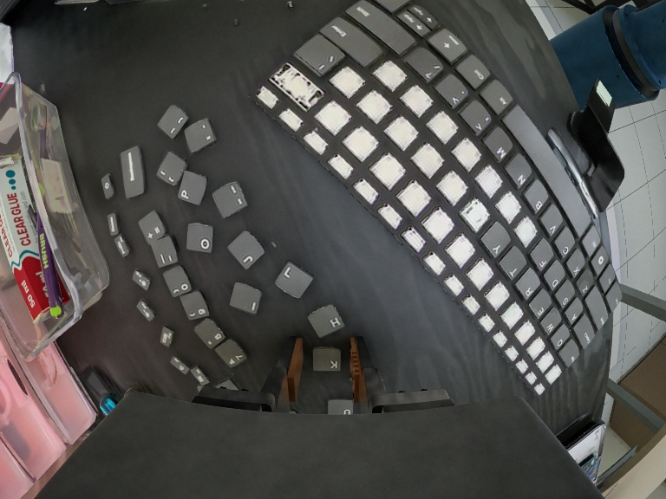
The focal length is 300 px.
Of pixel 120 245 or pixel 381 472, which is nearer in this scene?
pixel 381 472

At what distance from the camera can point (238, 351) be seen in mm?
157

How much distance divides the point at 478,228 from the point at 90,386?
0.301 meters

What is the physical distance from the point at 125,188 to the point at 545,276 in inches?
10.01

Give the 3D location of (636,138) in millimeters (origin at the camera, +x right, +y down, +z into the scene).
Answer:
(1456, -534, 807)

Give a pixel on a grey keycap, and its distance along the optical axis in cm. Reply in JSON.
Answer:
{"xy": [181, 281], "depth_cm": 15.0}

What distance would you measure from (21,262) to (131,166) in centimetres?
11.6

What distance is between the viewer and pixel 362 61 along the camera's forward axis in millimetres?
128

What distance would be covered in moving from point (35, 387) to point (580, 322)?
0.401 m

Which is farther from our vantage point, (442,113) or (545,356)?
(545,356)

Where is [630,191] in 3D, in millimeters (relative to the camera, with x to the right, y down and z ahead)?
(1372, -266, 854)

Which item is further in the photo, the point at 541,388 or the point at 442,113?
the point at 541,388

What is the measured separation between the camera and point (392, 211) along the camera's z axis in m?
0.143

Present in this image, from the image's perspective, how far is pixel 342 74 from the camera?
0.131m

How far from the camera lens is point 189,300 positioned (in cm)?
15.1

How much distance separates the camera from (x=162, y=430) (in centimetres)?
6.0

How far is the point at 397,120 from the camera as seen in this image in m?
0.135

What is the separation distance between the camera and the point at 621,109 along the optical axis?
2.585 feet
